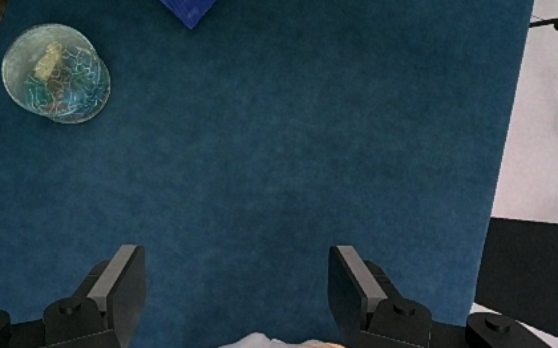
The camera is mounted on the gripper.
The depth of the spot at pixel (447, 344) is 4 in.
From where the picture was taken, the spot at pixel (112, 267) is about 5 in away.
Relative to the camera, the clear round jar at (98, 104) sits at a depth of 18 in.
